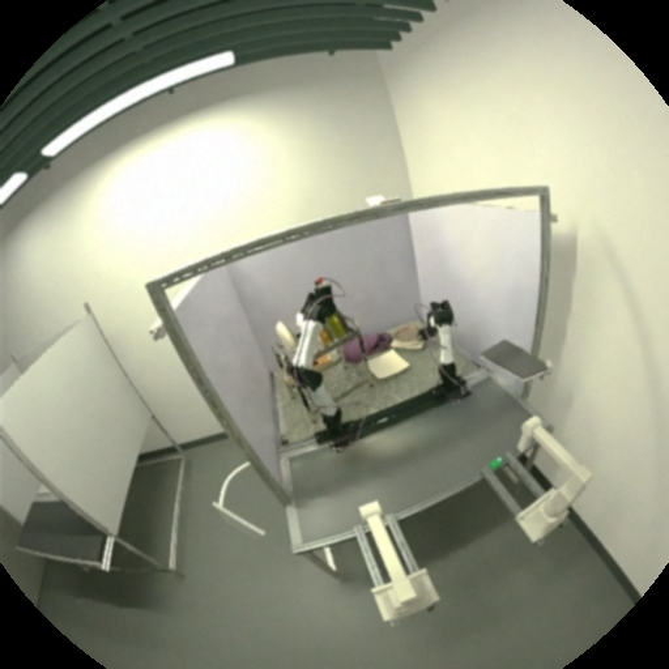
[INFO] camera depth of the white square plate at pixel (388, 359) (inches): 66.2
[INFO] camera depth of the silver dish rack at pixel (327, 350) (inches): 50.7
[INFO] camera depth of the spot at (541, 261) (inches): 31.5
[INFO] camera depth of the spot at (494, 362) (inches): 37.3
